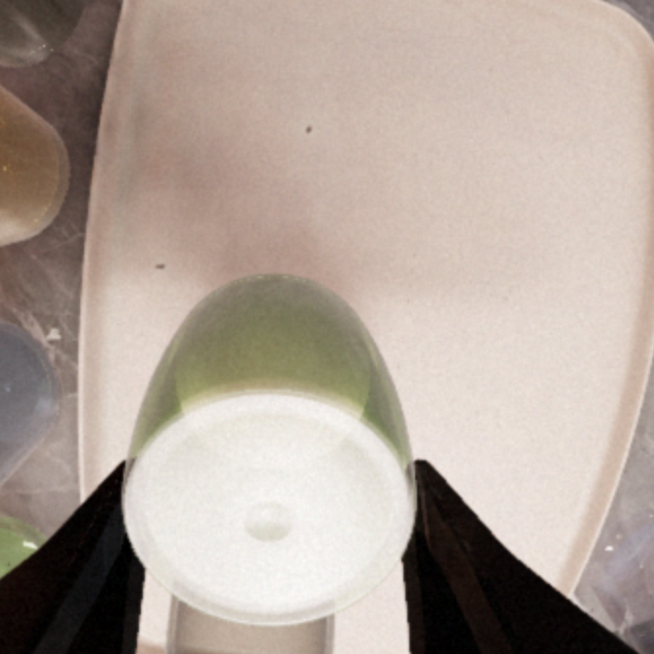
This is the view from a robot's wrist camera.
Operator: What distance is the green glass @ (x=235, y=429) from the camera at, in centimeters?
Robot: 7.5 centimeters or so.
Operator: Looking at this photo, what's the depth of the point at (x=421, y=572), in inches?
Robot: Depth: 3.4 inches.
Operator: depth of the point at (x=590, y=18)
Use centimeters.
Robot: Its depth is about 18.2 centimeters.
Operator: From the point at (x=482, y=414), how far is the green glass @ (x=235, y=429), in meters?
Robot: It's about 0.165 meters.
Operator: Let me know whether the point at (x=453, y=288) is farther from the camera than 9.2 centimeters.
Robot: Yes.
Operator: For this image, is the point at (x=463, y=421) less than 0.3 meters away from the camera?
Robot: Yes.
